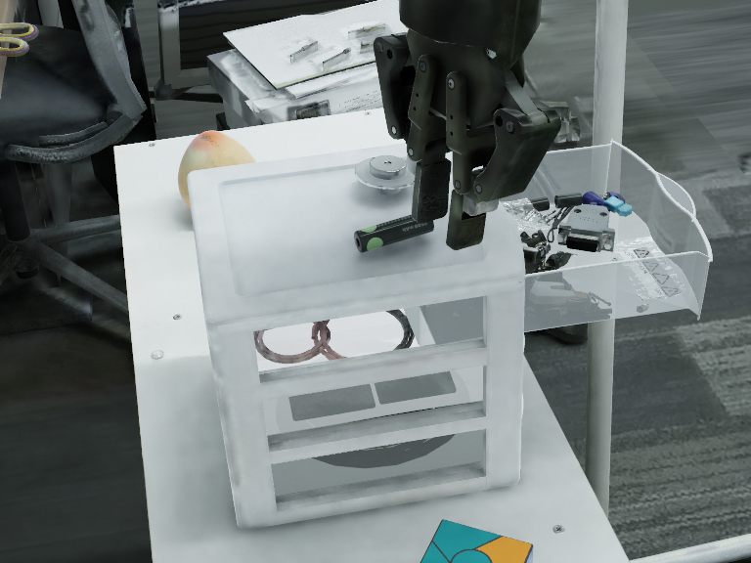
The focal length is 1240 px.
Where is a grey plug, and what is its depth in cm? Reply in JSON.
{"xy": [595, 220], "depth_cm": 87.2}
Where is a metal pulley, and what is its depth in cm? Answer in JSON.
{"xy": [393, 175], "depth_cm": 81.5}
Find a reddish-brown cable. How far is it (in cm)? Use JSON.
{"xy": [321, 345], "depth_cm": 86.4}
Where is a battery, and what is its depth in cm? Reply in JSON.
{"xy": [384, 236], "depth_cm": 76.7}
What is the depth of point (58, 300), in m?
2.366
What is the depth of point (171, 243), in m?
1.106
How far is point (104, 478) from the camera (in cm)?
200.1
